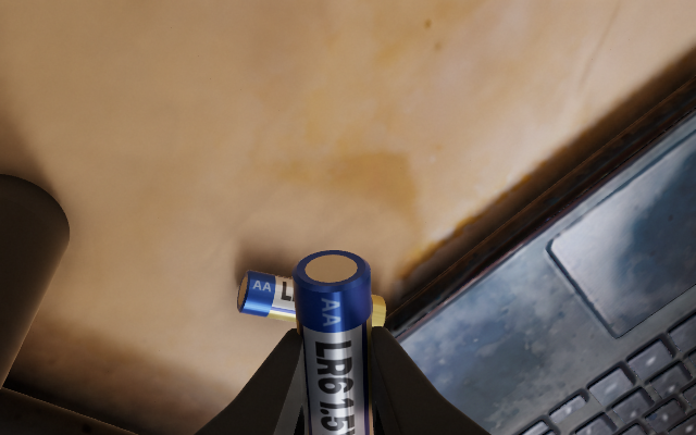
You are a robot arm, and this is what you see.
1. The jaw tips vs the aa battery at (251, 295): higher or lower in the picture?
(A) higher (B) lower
(B) lower
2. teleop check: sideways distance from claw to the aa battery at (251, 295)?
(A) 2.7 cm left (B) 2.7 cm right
(A) 2.7 cm left
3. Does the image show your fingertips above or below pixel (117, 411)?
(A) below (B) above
(B) above
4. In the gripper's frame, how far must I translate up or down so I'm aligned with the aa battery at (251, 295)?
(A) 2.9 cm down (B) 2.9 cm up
(A) 2.9 cm down
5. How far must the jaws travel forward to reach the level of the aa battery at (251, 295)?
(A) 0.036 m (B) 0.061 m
(B) 0.061 m
